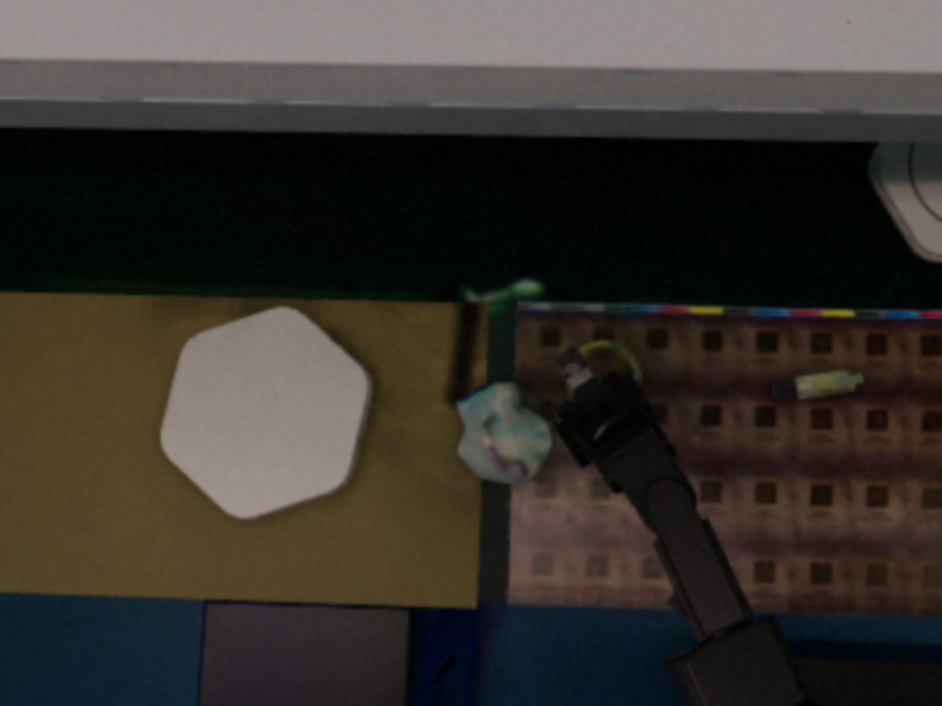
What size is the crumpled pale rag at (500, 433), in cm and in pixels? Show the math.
Actual size ≈ 12.5 cm
Edges: (470, 394), (532, 476)
Size in the image = √((532 − 470)² + (476 − 394)²) = 103 px
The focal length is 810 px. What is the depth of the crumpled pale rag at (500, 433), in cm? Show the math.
Distance = focal length × actual size / size in the image = 810 × 12.5 / 103 = 98.3 cm
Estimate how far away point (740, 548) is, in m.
0.977
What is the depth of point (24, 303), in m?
1.028
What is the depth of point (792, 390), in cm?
98.4
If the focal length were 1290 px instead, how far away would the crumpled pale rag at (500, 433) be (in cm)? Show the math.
Distance = focal length × actual size / size in the image = 1290 × 12.5 / 103 = 156.6 cm
